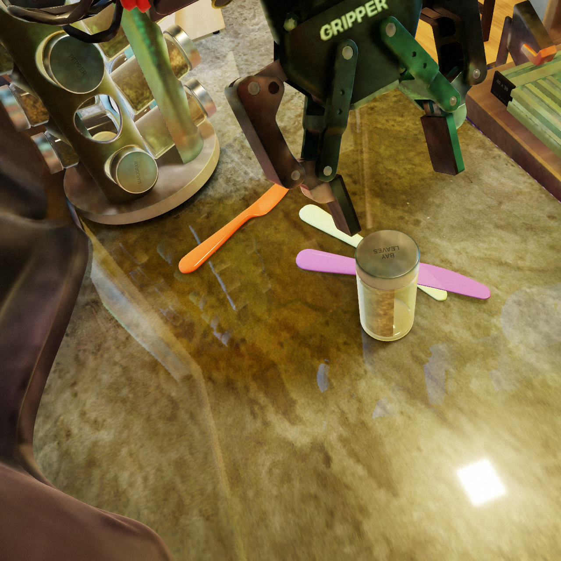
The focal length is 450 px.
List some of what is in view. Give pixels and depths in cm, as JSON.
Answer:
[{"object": "spice jar", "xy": [64, 53], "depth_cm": 35.1}, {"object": "purple plastic knife", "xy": [464, 285], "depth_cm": 37.7}]

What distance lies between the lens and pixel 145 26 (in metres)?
0.406

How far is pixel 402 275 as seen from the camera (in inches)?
11.66

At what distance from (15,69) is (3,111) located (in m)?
0.225

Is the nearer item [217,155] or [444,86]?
[444,86]

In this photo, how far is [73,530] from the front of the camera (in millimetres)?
275

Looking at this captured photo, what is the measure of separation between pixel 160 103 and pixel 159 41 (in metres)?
0.056

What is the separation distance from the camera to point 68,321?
1.461 feet

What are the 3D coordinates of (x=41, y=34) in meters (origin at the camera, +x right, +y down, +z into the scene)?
(-0.189, -0.195, 0.354)

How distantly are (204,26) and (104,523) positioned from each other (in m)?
0.719

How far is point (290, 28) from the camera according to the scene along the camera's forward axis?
213 mm

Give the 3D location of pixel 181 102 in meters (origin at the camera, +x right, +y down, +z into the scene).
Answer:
(-0.105, -0.189, 0.474)

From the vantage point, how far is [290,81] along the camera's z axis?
23.6 centimetres

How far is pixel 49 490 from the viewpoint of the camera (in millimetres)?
301

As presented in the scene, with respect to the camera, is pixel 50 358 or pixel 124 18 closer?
pixel 124 18

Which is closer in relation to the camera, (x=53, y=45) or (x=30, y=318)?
(x=53, y=45)

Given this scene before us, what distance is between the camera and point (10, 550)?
9.73 inches

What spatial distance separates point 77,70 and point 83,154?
101 millimetres
